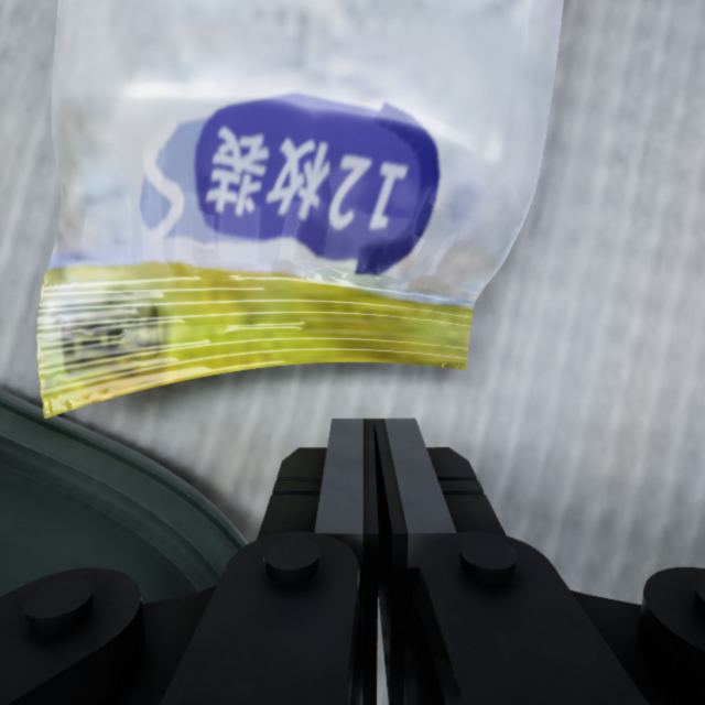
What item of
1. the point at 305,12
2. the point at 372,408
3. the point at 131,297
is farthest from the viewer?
the point at 372,408

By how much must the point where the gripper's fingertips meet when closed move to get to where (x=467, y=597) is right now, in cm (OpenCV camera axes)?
(0.6, -0.2, -4.3)

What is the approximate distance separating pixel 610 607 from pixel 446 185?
75 millimetres

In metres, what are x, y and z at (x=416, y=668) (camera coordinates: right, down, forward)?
(0.006, 0.029, 0.054)

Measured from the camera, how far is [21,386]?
14.2cm

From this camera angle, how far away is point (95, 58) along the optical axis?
104mm

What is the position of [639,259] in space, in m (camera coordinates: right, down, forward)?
(0.072, -0.023, 0.144)

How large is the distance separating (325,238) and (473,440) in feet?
0.20

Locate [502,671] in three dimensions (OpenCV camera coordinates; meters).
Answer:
(0.010, 0.022, 0.040)

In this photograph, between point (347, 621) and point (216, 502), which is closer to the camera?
point (347, 621)

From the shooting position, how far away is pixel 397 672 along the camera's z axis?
0.06 meters

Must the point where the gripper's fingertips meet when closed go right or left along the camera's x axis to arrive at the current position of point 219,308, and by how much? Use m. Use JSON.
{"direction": "left", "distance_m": 0.031}

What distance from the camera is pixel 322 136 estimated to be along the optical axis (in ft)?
0.34

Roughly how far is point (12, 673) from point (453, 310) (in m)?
0.10

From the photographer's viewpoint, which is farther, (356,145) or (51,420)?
(51,420)

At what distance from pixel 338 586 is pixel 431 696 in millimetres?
14

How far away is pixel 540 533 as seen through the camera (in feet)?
0.46

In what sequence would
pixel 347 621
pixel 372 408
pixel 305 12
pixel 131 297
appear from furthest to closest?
pixel 372 408
pixel 131 297
pixel 305 12
pixel 347 621

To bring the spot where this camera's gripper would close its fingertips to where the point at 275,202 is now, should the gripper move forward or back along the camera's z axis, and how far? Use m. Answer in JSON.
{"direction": "forward", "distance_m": 0.018}

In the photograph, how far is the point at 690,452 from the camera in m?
0.14

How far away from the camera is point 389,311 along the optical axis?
11.9cm

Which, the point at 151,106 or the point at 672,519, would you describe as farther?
the point at 672,519

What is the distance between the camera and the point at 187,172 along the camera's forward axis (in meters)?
0.11

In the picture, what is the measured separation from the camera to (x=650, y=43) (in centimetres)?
14.8

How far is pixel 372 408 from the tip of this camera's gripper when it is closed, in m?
0.05

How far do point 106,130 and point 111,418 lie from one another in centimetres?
6.9
